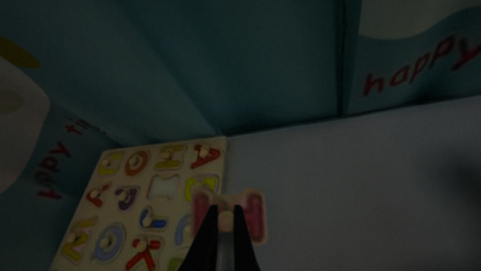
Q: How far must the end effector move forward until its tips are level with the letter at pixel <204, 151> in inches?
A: Approximately 4.6 inches.
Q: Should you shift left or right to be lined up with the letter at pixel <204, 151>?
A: Left.
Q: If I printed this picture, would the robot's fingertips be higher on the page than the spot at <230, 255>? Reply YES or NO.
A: YES.
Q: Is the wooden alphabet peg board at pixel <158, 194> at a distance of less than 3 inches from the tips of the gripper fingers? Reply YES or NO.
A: NO.
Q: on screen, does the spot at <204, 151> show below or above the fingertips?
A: Above.
